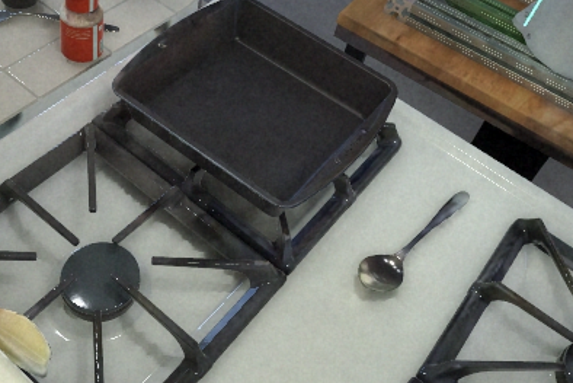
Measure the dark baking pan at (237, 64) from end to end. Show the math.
Physical size ≈ 24.0 cm
Edges: (164, 30), (352, 164)
Size in the image = √((352 - 164)² + (164 - 30)²) = 231 px
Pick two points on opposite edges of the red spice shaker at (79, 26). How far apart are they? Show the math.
Physical size ≈ 4.6 cm
Edges: (59, 26), (103, 26)
Size in the image = 103 - 59 = 44 px
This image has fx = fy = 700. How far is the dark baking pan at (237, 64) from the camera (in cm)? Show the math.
Distance from the camera = focal length × physical size / size in the image = 700 × 24.0 / 231 = 72.7 cm
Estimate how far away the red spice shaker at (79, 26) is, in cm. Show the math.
Distance from the camera = focal length × physical size / size in the image = 700 × 4.6 / 44 = 73.2 cm
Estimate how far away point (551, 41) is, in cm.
95.4
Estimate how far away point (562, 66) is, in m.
0.95
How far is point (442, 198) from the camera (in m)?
0.74
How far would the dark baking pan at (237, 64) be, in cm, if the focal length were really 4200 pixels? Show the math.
Distance from the camera = focal length × physical size / size in the image = 4200 × 24.0 / 231 = 436.4 cm
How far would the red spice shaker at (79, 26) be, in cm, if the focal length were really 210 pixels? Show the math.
Distance from the camera = focal length × physical size / size in the image = 210 × 4.6 / 44 = 22.0 cm
